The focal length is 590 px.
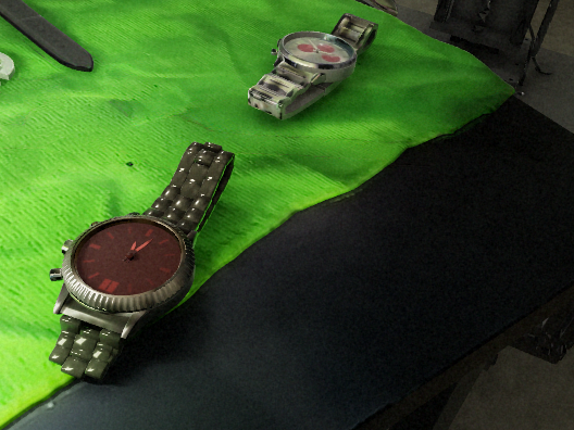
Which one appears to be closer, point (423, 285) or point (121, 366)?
point (121, 366)

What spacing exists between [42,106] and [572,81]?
0.88 m

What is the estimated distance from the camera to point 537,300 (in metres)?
0.21

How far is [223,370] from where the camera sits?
0.18 m

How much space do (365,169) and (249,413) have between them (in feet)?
0.42

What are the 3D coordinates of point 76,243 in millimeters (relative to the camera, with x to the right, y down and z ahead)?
(-64, 9, 183)

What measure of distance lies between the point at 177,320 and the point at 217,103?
13.1cm

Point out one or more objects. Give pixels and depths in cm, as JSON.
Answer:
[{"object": "silver watch", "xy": [311, 76], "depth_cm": 29.0}, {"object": "dark metal watch", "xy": [144, 269], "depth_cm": 18.0}]

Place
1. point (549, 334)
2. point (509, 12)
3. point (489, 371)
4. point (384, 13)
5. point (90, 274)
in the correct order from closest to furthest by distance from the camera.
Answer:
point (90, 274), point (384, 13), point (549, 334), point (509, 12), point (489, 371)

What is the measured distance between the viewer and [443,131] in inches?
11.51

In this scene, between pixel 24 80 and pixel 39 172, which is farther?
pixel 24 80

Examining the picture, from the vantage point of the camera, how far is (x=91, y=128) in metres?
0.26

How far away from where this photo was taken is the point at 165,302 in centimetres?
17.4

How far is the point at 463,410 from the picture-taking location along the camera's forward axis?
3.015 feet

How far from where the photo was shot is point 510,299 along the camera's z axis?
0.700ft

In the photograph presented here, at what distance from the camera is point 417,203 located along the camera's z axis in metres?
0.25

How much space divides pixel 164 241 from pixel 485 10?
2.660ft

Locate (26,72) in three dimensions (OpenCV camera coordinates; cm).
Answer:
(-12.6, -6.9, 29.0)
